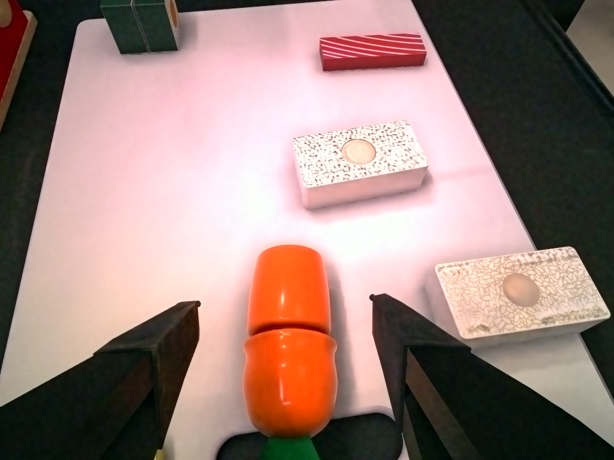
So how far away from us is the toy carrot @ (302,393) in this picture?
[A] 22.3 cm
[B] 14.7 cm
[B] 14.7 cm
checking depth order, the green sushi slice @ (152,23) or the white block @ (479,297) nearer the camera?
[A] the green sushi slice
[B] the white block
[B] the white block
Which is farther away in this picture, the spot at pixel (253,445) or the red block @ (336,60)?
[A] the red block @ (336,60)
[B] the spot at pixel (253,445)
[A] the red block @ (336,60)
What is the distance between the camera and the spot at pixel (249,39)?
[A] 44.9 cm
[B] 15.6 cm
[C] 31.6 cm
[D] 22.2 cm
[C] 31.6 cm
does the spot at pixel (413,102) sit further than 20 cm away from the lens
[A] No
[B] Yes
[B] Yes
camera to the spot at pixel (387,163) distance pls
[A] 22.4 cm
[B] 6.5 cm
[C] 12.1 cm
[A] 22.4 cm
